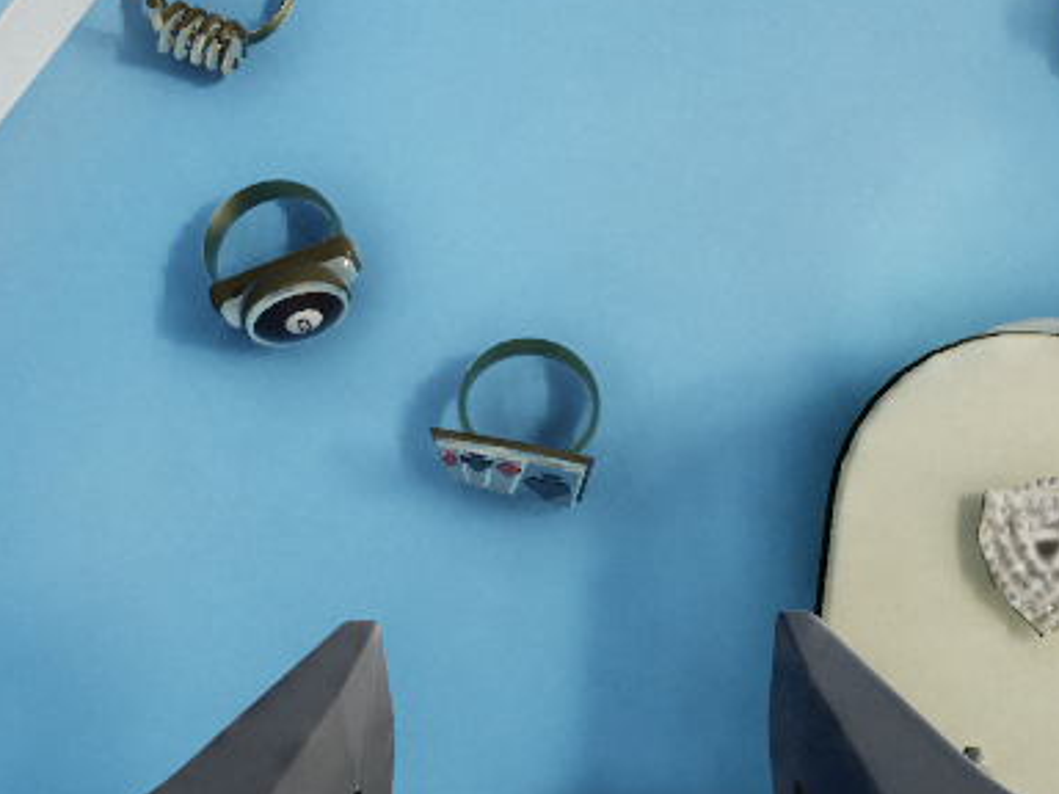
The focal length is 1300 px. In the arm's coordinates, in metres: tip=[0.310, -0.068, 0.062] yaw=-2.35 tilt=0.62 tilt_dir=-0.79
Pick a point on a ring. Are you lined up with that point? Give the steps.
Ring: at (544, 467)
Where the gripper would land if it went straight down: (586, 616)
Error right in the image ≈ -0.006 m
Error up in the image ≈ 0.020 m
Image right, in the arm's axes = (cos(yaw), sin(yaw)) = (cos(-2.35), sin(-2.35)) = (-0.703, -0.711)
Image up, in the arm's axes = (-sin(yaw), cos(yaw)) = (0.711, -0.703)
Move = error right · image right + error up · image up = -0.006 · (-0.703, -0.711) + 0.020 · (0.711, -0.703) = (0.018, -0.010) m
New position = tip + move = (0.310, -0.068) + (0.018, -0.010) = (0.328, -0.078) m
Distance to move = √(0.018² + (-0.010)²) = 0.021 m
Lined up (within 0.02 m)? 0.021 ≥ 0.02, so no
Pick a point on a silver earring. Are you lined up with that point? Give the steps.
Silver earring: at (1054, 538)
Where the gripper would land if it went straight down: (586, 616)
Error right in the image ≈ 0.056 m
Error up in the image ≈ 0.010 m
Image right, in the arm's axes = (cos(yaw), sin(yaw)) = (cos(-2.35), sin(-2.35)) = (-0.703, -0.711)
Image up, in the arm's axes = (-sin(yaw), cos(yaw)) = (0.711, -0.703)
Move = error right · image right + error up · image up = 0.056 · (-0.703, -0.711) + 0.010 · (0.711, -0.703) = (-0.032, -0.047) m
New position = tip + move = (0.310, -0.068) + (-0.032, -0.047) = (0.278, -0.115) m
Distance to move = √((-0.032)² + (-0.047)²) = 0.057 m
Lined up (within 0.02 m)? 0.057 ≥ 0.02, so no
